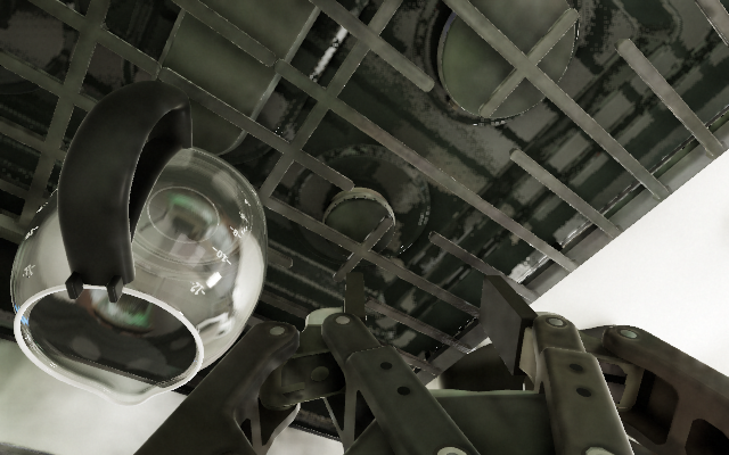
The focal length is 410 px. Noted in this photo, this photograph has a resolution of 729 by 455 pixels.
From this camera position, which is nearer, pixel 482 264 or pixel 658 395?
pixel 658 395

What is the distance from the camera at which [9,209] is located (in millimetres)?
368

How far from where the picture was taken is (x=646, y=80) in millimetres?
303

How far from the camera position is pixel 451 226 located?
1.462ft

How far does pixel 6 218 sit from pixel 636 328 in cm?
44.0

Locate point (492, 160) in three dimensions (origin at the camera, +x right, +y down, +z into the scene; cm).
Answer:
(12.8, -6.7, 40.7)

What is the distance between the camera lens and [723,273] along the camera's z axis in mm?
474

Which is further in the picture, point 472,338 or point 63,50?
point 472,338

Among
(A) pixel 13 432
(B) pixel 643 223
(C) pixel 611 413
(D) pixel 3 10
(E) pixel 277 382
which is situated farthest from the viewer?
(B) pixel 643 223

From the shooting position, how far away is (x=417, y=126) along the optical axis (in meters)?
0.380

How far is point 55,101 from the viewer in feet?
1.139

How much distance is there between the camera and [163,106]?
0.726 feet

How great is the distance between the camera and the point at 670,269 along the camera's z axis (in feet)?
1.523

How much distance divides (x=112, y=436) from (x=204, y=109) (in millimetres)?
259

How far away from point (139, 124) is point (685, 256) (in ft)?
1.771

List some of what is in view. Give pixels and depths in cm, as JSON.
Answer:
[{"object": "clear glass coffee pot", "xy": [181, 270], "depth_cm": 22.4}, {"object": "stove grate", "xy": [368, 35], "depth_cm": 27.3}]

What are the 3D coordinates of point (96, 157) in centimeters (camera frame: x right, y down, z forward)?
(-12.0, -3.1, 18.3)

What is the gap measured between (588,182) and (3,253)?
53.8 cm
